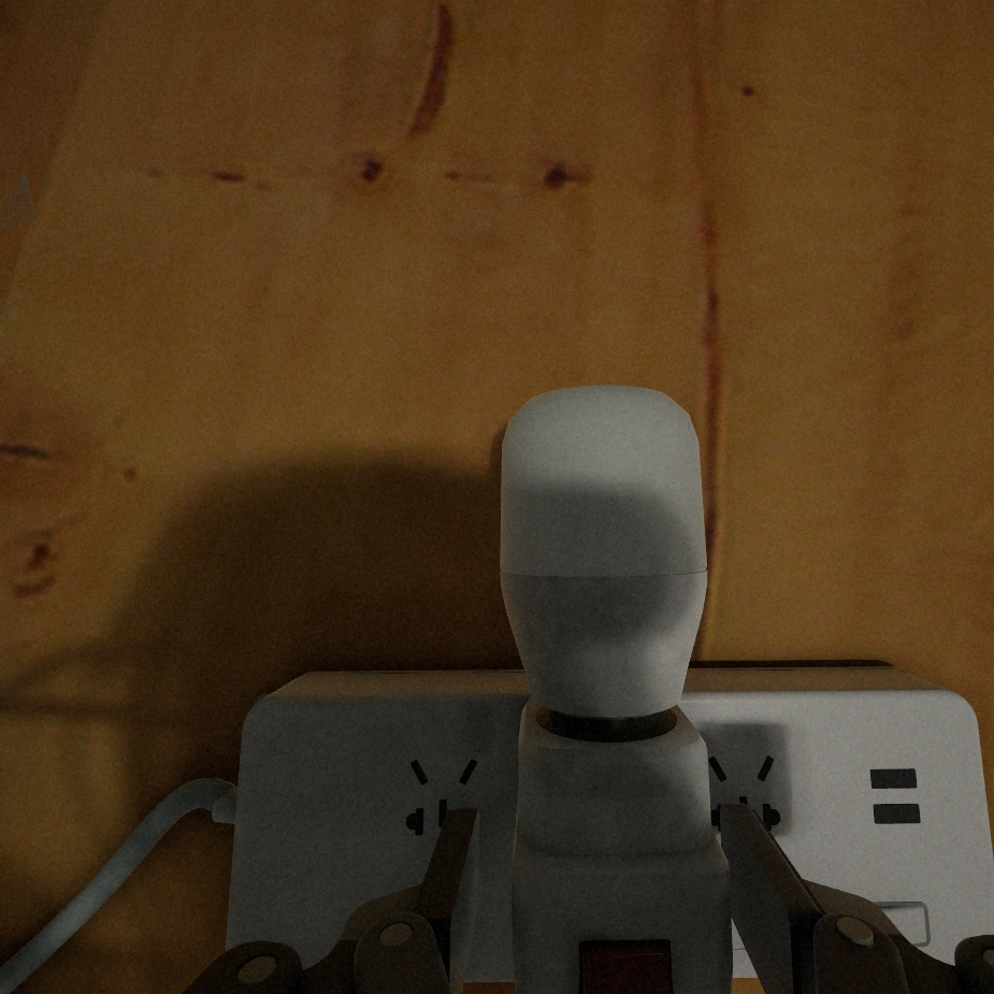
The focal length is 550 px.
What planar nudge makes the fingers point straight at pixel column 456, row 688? Left by 4.0 cm, then up by 2.6 cm.
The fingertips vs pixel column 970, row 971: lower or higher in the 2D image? Higher.
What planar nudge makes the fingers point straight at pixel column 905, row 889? Right by 8.5 cm, then down by 2.4 cm.
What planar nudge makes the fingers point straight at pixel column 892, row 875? Right by 8.2 cm, then down by 2.0 cm.
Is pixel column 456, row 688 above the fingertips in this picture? Yes.
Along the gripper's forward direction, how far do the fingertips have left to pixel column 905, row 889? 2.1 cm.
